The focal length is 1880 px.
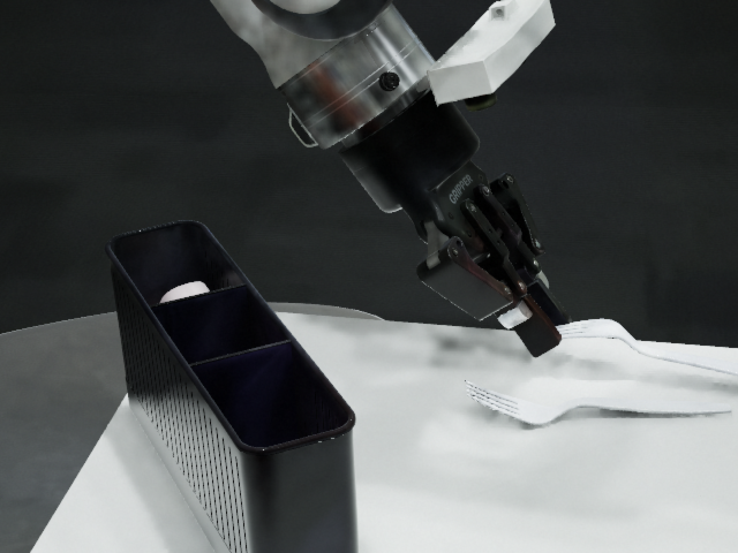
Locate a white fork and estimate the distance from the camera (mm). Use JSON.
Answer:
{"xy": [699, 361], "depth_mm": 1145}

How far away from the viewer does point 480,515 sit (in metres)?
1.035

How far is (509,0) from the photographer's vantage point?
1.144 m

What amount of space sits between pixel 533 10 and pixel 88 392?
67.0 cm

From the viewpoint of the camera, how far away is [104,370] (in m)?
1.675

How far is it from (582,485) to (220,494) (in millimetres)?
219

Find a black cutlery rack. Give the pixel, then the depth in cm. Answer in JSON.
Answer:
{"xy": [257, 490], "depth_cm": 90.5}

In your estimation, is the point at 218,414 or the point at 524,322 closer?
the point at 218,414

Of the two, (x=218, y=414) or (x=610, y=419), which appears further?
(x=610, y=419)

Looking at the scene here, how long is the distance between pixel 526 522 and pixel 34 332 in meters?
0.812

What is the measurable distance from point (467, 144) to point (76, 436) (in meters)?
0.597

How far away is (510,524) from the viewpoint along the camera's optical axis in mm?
1026

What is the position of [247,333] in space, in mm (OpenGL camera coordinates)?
(-68, -32, -1056)

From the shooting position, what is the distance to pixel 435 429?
1.116 metres

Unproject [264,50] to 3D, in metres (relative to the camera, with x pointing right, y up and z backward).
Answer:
(-0.062, 0.136, -1.123)

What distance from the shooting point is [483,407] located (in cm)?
113.7

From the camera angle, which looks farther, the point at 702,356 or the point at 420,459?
the point at 702,356

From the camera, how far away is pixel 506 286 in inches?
44.73

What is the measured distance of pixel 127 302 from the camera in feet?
3.524
